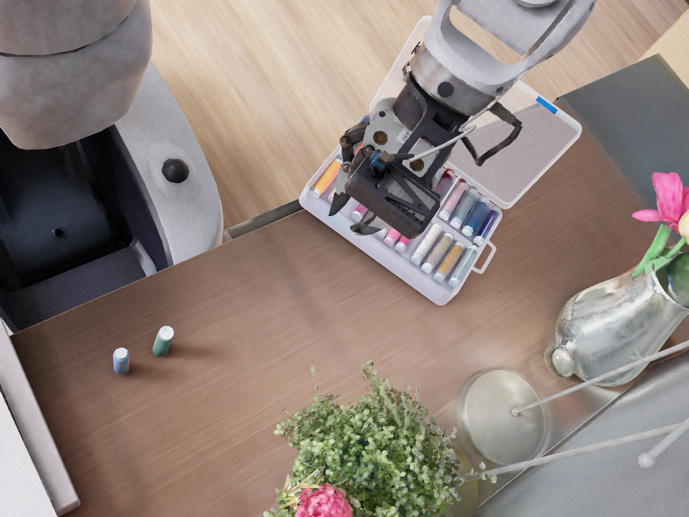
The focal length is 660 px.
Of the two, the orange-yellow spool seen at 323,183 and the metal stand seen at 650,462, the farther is the orange-yellow spool.
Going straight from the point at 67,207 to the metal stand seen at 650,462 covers 108.3 centimetres.
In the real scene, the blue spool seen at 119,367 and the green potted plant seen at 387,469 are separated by 28.6 centimetres, point to point.
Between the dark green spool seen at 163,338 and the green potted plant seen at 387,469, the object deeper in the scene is the dark green spool.
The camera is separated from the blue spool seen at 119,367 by 65.4 centimetres.
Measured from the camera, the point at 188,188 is 118.8 centimetres away.
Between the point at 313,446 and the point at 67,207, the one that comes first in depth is the point at 313,446.
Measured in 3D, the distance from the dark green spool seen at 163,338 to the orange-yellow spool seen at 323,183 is 27.6 centimetres.
